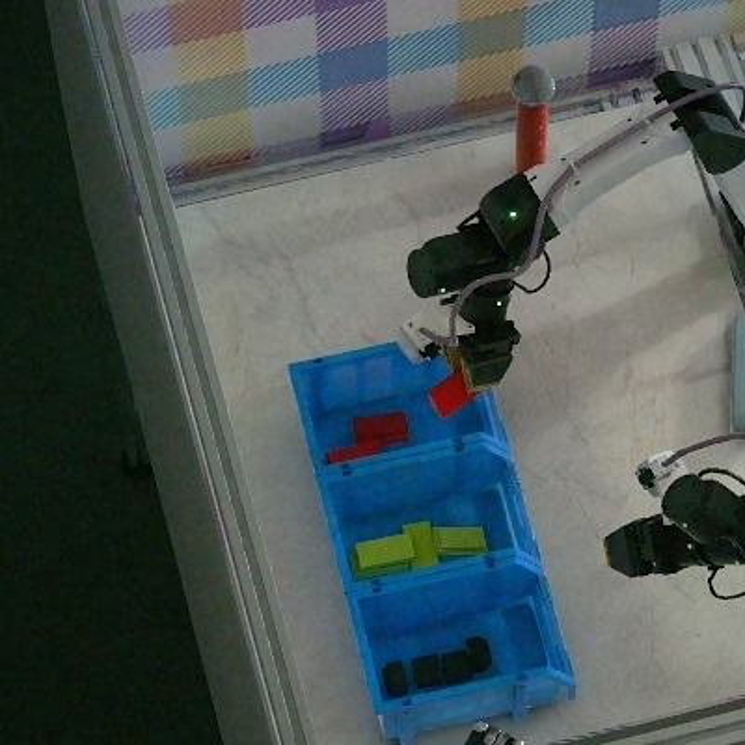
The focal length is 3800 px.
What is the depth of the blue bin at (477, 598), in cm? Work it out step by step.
Physical span ≈ 23.7 cm
Edges: (363, 672), (560, 628)
Apparent span = √((560 - 363)² + (672 - 628)²) = 202 px
Distance = focal length · physical span / apparent span = 3800 · 23.7 / 202 = 445.8 cm
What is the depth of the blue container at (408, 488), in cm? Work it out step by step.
Physical span ≈ 23.6 cm
Edges: (331, 543), (525, 502)
Apparent span = √((525 - 331)² + (543 - 502)²) = 198 px
Distance = focal length · physical span / apparent span = 3800 · 23.6 / 198 = 452.9 cm
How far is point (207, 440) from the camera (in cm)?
348.6
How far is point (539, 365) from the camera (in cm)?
459.2
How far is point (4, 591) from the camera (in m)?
5.26
